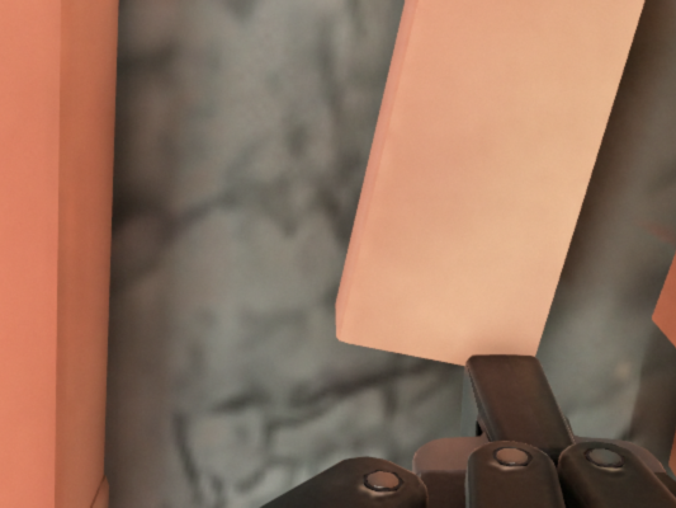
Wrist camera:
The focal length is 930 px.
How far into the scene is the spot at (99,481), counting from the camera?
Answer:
19.1 centimeters.
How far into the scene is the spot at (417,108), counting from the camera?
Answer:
15.2 centimeters.
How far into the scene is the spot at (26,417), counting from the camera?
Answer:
15.3 centimeters.
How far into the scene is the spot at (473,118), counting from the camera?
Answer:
15.2 centimeters.
